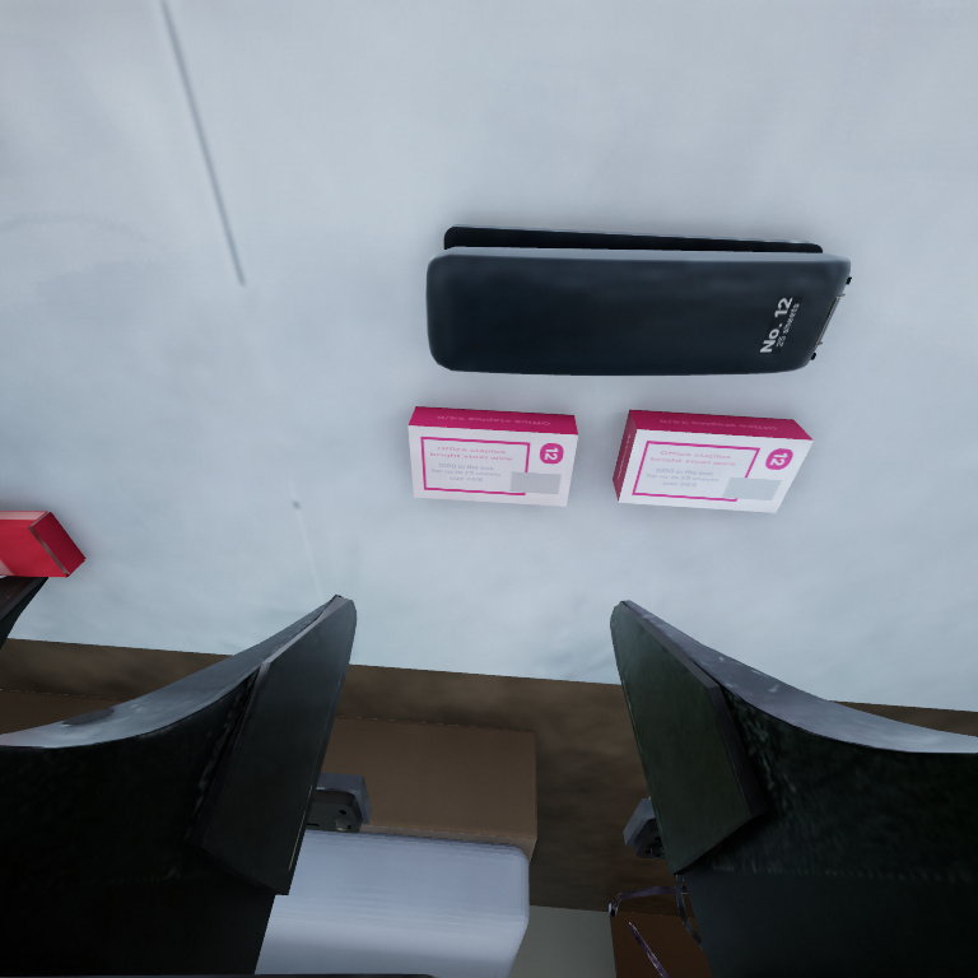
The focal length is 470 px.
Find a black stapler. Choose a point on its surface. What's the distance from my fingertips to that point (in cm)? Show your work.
Where the fingertips would meet: at (481, 596), depth ~ 13.9 cm
Black stapler: at (469, 304), depth ~ 12.3 cm
Forward = object depth - fingertip depth = 12.3 - 13.9 = -1.6 cm
Right of the fingertips ~ -0.3 cm
Down from the fingertips ~ -8.0 cm
Total distance = sqrt(forward**2 + right**2 + down**2) = sqrt((-1.6)**2 + (-0.3)**2 + (-8.0)**2) = 8.2 cm
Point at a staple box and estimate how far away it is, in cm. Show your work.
Location: (754, 452)
Edges: (619, 455), (799, 467)
Apparent size = sqrt((799 - 619)**2 + (467 - 455)**2) = 180 px
Real size ~ 6.9 cm
Distance from the camera = focal length * real size / apparent size = 470 * 6.9 / 180 = 18.0 cm
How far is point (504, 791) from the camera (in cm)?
140.0
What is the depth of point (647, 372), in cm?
13.7
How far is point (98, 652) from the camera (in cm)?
142.2
